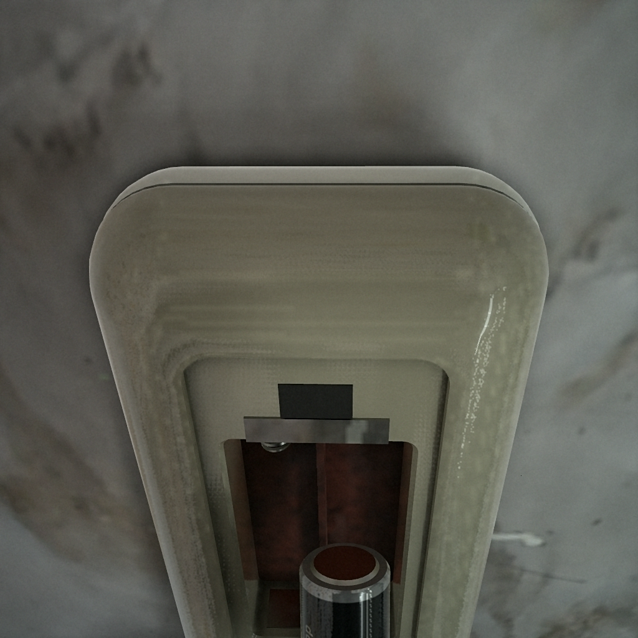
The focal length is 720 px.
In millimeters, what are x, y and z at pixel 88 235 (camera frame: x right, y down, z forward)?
(-30, -11, 92)

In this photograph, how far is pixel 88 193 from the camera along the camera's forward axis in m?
0.09

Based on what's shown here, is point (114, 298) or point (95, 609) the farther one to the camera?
point (95, 609)

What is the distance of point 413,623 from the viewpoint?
0.10 metres

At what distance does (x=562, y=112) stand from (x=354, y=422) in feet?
0.14

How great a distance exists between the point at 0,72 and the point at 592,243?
73 millimetres

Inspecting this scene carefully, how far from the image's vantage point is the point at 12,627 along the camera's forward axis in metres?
0.15

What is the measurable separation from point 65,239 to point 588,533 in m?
0.10

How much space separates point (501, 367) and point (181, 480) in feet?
0.13

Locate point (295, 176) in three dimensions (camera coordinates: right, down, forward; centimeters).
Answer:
(-0.2, -1.4, 7.3)

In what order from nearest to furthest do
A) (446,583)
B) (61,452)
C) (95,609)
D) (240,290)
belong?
(240,290), (446,583), (61,452), (95,609)

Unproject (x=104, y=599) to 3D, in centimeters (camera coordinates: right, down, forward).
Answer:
(-4.2, 5.5, 14.2)

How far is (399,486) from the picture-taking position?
0.328ft

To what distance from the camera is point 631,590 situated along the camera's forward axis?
0.446ft

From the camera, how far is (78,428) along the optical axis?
0.11 m

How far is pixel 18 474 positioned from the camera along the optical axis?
0.394 ft

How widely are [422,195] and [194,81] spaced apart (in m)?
0.03

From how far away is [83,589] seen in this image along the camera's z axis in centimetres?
14.0

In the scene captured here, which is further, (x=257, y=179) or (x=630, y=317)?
(x=630, y=317)

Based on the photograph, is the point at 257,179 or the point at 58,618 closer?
the point at 257,179

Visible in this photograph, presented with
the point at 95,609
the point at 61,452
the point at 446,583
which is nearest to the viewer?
the point at 446,583

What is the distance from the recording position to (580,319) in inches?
3.85
